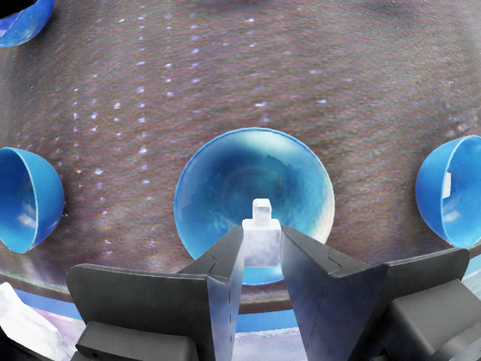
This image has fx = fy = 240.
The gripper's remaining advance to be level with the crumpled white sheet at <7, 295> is 0.018 meters.
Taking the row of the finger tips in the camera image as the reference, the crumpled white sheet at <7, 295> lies below it.
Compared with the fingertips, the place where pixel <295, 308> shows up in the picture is lower.
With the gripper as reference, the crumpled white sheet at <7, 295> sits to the left.
